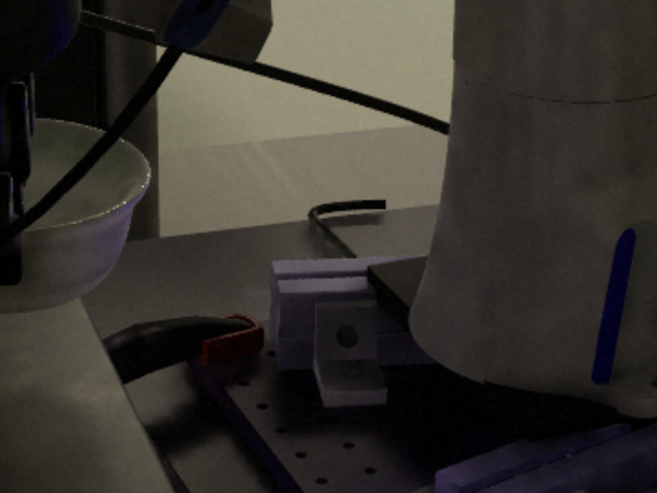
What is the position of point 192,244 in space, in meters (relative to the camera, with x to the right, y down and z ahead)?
(-0.082, -0.001, 1.274)

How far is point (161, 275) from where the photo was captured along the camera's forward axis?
123.5 cm

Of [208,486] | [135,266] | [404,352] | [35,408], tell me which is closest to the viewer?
[35,408]

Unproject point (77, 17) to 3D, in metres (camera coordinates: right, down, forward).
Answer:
(-0.087, -0.079, 0.728)

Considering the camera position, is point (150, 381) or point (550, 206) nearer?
point (550, 206)

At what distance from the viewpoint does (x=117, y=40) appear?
6.562ft

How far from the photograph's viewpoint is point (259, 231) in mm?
1293

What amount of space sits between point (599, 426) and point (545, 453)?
0.118 feet

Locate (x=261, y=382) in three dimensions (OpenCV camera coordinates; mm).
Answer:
(-35, 70, 1094)

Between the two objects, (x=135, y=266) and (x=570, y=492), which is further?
(x=135, y=266)

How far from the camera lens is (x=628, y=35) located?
927 millimetres

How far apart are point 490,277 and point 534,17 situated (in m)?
0.13

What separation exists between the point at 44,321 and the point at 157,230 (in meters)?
1.18

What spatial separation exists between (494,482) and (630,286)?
0.11 m

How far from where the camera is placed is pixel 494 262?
38.54 inches

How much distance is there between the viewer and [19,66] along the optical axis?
2.332 feet

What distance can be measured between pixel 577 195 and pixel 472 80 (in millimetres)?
71

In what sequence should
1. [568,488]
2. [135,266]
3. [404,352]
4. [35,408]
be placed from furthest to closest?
[135,266] > [404,352] > [568,488] > [35,408]

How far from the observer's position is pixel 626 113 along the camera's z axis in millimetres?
943

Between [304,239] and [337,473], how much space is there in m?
0.29

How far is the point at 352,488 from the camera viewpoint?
100.3 cm

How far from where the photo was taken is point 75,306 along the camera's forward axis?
36.96 inches

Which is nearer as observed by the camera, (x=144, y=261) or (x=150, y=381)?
(x=150, y=381)
